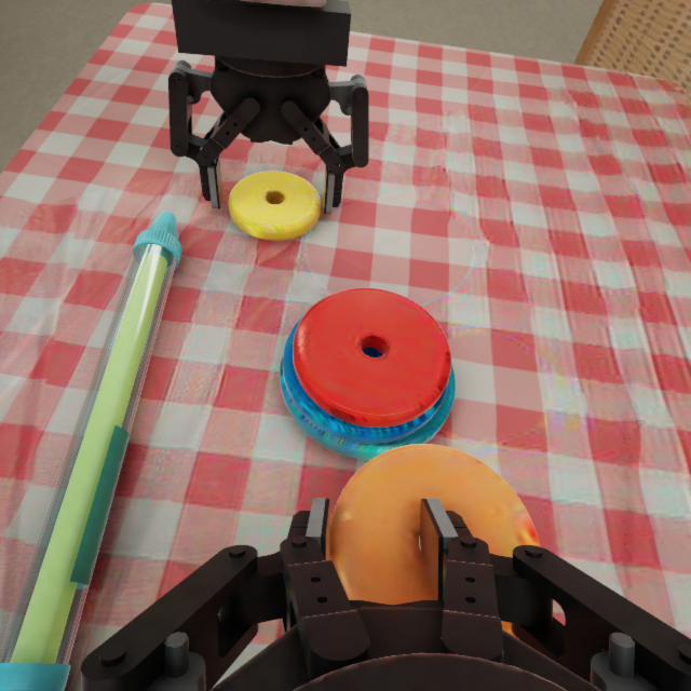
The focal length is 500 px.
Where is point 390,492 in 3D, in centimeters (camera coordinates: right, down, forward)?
(1.9, 6.2, 20.8)

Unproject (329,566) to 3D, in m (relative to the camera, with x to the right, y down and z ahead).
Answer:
(-0.004, 0.059, 0.131)

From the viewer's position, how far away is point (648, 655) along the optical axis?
10.6cm

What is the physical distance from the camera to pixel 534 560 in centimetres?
14.4

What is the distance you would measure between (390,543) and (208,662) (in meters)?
0.088

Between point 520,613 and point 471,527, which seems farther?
point 471,527

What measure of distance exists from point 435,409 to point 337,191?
20.5 centimetres

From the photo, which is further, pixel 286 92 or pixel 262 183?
pixel 262 183

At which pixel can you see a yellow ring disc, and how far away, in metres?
(268,209), 0.408 metres

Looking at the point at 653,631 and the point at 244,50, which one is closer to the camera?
the point at 653,631

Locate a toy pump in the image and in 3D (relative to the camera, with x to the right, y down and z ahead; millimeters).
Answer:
(126, 365), at (-131, 12, 297)

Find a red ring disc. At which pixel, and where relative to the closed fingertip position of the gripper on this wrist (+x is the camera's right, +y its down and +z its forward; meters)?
(396,397), offset (0.018, -0.041, 0.092)

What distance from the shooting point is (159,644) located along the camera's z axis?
0.355ft

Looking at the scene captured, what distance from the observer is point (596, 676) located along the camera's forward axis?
0.110m

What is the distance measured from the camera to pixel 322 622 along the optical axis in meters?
0.104

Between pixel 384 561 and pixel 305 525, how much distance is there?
0.123ft

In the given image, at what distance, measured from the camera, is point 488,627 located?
10.2 cm

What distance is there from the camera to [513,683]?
6.4cm

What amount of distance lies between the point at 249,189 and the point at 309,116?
91mm

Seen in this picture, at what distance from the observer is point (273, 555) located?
0.158m
